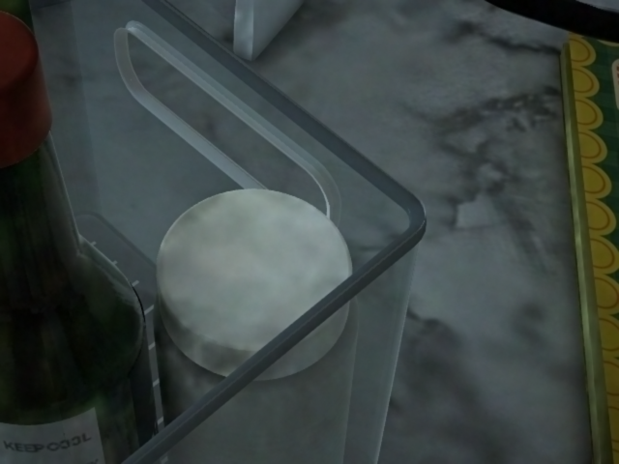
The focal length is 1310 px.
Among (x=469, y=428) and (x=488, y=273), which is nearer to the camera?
(x=469, y=428)

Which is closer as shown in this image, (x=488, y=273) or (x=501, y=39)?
(x=488, y=273)

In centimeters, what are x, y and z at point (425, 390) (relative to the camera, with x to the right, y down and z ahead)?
(3.6, 4.9, 40.9)

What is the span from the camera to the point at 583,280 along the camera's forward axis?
0.427 metres

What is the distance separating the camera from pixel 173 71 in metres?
0.490

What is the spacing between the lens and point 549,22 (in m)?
0.178

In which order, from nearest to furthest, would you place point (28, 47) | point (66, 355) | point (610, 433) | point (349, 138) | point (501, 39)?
point (28, 47), point (66, 355), point (610, 433), point (349, 138), point (501, 39)

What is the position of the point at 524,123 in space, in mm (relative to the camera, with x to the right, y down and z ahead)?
(79, -40, 480)

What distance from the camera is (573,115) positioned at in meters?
0.471

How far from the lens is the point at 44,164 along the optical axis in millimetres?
252

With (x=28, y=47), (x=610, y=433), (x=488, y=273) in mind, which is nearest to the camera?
(x=28, y=47)

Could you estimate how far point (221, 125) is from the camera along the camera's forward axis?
0.474m

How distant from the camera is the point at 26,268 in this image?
26.6 cm

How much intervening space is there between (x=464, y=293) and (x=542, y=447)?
2.36 inches

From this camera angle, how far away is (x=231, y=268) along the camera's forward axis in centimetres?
30.8

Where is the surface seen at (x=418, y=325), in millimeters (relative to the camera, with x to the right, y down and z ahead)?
(35, 30, 424)

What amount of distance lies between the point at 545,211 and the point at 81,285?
0.217 metres

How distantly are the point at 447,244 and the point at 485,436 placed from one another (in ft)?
0.242

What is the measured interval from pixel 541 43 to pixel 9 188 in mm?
303

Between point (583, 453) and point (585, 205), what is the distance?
91mm

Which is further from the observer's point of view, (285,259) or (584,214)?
(584,214)

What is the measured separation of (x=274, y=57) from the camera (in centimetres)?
49.6

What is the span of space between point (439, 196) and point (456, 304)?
45mm
